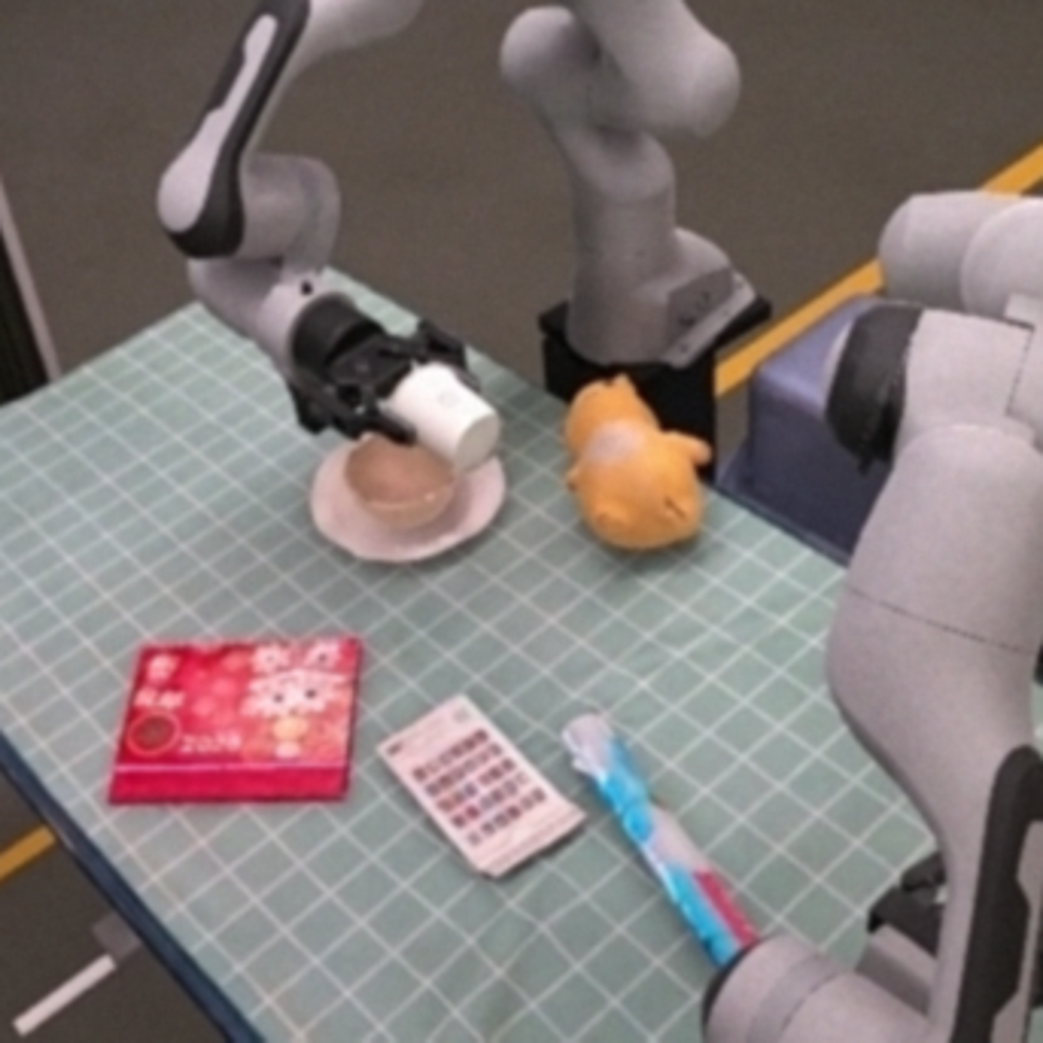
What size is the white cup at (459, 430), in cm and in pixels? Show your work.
Physical size: about 9.8 cm
Edges: (406, 377), (489, 460)
Apparent size = sqrt((489 - 406)^2 + (460 - 377)^2) = 117 px
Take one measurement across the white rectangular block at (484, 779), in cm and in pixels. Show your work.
Physical size: about 9.8 cm
Edges: (434, 822), (518, 751)
Apparent size = sqrt((518 - 434)^2 + (822 - 751)^2) = 110 px
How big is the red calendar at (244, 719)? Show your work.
Physical size: about 21.6 cm
Edges: (124, 722), (355, 718)
Apparent size = sqrt((355 - 124)^2 + (722 - 718)^2) = 231 px
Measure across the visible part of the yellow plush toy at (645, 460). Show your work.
Physical size: about 13.0 cm
Edges: (575, 460), (708, 460)
Apparent size = 708 - 575 = 133 px
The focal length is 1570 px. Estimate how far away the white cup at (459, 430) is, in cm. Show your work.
Distance from the camera = focal length * physical size / apparent size = 1570 * 9.8 / 117 = 131.5 cm
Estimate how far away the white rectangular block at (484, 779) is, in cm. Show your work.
Distance from the camera = focal length * physical size / apparent size = 1570 * 9.8 / 110 = 139.9 cm
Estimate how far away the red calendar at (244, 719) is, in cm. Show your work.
Distance from the camera = focal length * physical size / apparent size = 1570 * 21.6 / 231 = 146.8 cm
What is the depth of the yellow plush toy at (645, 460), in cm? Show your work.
Distance from the camera = focal length * physical size / apparent size = 1570 * 13.0 / 133 = 153.5 cm
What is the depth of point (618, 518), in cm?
149.4
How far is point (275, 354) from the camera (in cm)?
142.3
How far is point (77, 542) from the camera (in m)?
1.679
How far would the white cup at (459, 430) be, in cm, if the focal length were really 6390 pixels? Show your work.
Distance from the camera = focal length * physical size / apparent size = 6390 * 9.8 / 117 = 535.2 cm
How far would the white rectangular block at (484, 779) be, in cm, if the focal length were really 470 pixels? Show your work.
Distance from the camera = focal length * physical size / apparent size = 470 * 9.8 / 110 = 41.9 cm
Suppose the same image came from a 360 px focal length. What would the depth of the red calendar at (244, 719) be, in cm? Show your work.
Distance from the camera = focal length * physical size / apparent size = 360 * 21.6 / 231 = 33.7 cm
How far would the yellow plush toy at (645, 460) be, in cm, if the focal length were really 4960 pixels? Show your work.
Distance from the camera = focal length * physical size / apparent size = 4960 * 13.0 / 133 = 484.8 cm
